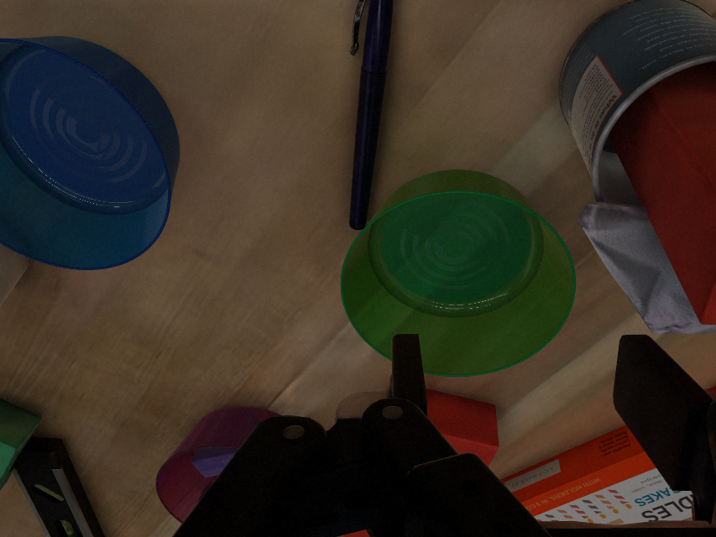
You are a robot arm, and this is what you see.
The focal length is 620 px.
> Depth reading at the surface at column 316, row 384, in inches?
~17.1 in
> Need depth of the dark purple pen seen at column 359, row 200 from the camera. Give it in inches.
~13.1 in
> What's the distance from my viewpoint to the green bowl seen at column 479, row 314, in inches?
~14.6 in
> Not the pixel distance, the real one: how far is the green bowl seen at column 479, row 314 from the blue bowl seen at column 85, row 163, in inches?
~9.5 in
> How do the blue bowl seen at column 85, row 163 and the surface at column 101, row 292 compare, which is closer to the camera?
the blue bowl seen at column 85, row 163
